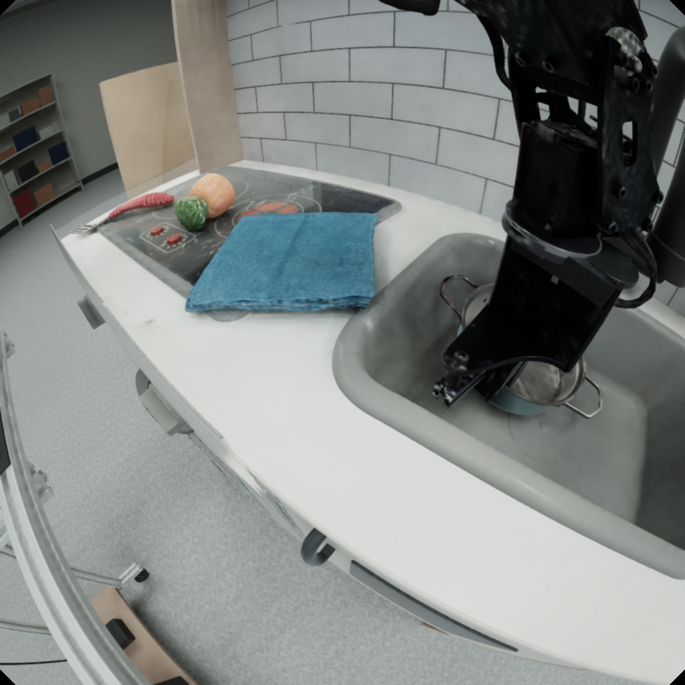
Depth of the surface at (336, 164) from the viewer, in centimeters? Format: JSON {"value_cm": 32.9}
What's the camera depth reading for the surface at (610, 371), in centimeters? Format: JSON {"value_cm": 20.0}
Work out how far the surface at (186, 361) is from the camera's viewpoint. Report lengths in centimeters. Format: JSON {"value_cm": 15.1}
